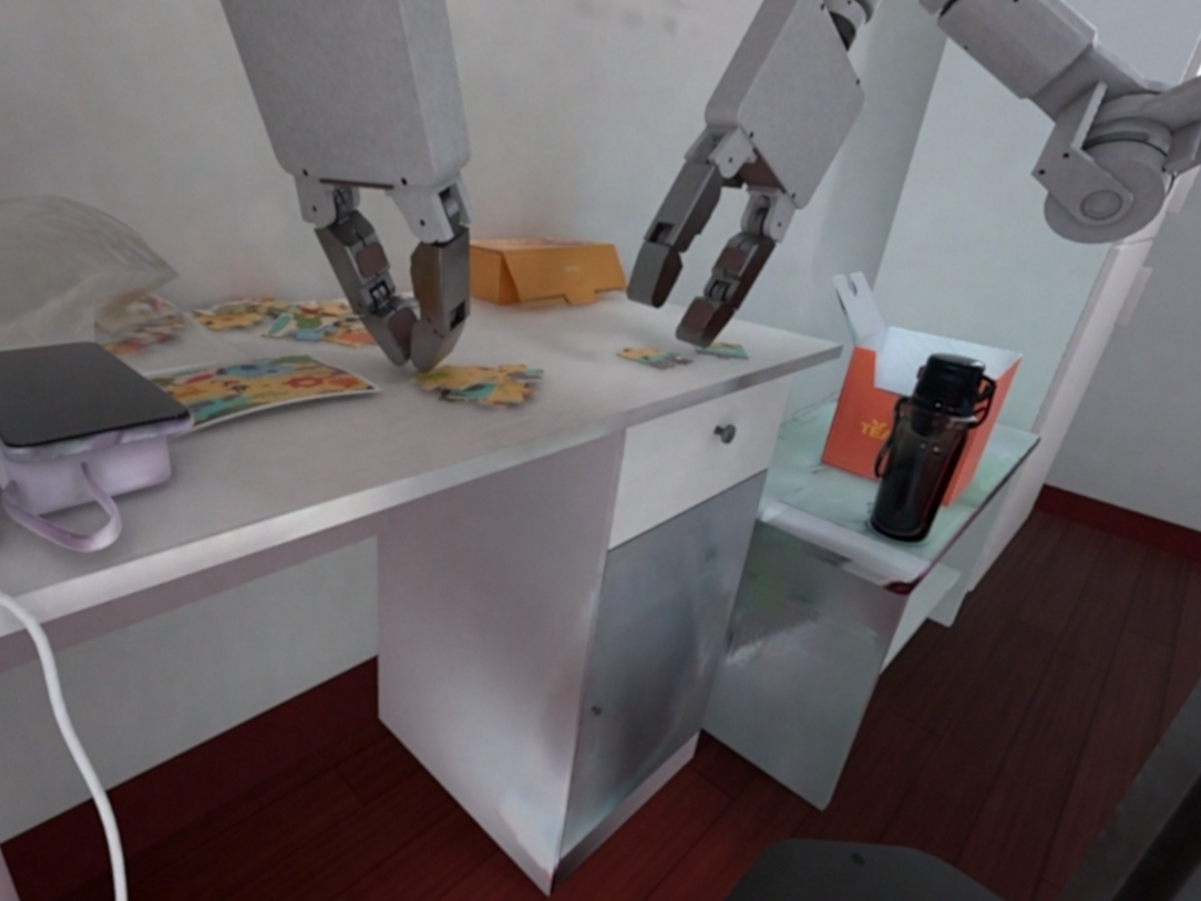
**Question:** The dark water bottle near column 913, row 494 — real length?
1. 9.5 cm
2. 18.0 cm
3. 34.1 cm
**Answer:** 2.

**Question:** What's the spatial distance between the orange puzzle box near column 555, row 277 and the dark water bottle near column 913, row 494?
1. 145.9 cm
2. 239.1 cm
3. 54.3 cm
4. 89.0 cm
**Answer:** 3.

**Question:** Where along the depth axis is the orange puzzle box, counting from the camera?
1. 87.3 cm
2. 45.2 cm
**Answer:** 1.

